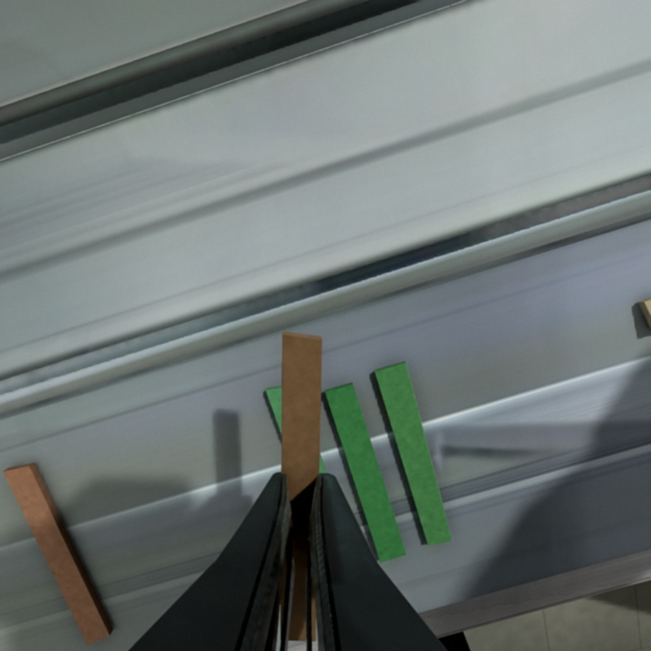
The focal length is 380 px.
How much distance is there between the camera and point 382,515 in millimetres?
150

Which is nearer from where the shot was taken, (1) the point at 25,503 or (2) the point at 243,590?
(2) the point at 243,590

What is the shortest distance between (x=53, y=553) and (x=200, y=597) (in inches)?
5.82

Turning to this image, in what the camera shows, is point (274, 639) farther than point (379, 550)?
No

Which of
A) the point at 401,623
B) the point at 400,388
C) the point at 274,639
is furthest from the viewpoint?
the point at 400,388

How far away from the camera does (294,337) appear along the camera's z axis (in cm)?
8.3

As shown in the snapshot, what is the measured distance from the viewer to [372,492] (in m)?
0.148

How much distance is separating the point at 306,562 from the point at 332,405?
5.6cm

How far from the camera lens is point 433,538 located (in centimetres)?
15.3

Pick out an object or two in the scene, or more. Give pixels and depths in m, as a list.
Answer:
- green bar (351, 409): 0.142 m
- reddish-brown bar (88, 619): 0.157 m

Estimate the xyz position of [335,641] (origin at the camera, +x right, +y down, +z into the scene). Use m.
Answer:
(0.001, 0.038, 0.045)

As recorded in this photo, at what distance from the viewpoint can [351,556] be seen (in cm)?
6.0

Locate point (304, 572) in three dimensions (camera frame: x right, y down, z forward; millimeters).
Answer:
(-5, 63, 96)

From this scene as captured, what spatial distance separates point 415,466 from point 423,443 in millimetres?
10

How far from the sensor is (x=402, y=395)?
5.55 inches

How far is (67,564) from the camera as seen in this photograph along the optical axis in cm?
15.2

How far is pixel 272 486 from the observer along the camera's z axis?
0.085m

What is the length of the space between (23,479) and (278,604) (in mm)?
125
